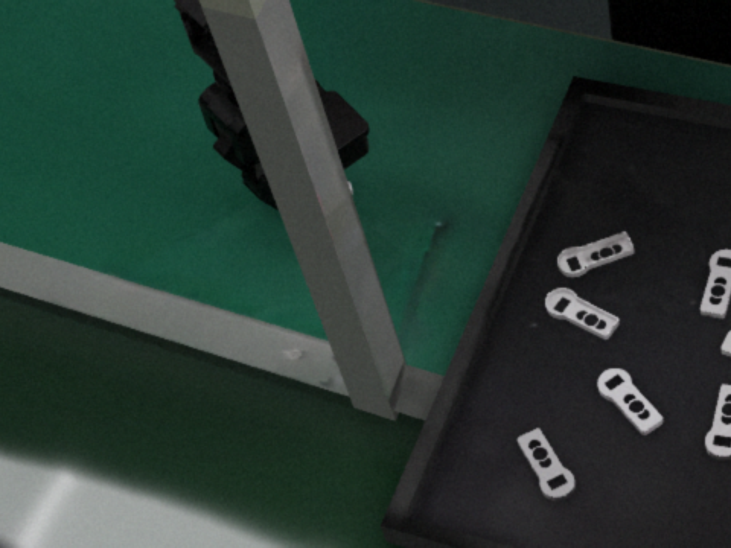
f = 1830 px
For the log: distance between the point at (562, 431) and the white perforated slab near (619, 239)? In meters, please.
About 0.17m
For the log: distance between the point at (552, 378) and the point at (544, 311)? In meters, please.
About 0.06m
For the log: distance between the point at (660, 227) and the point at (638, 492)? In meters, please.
About 0.23m
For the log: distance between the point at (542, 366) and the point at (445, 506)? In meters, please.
About 0.13m
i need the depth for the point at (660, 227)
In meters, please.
About 1.40m
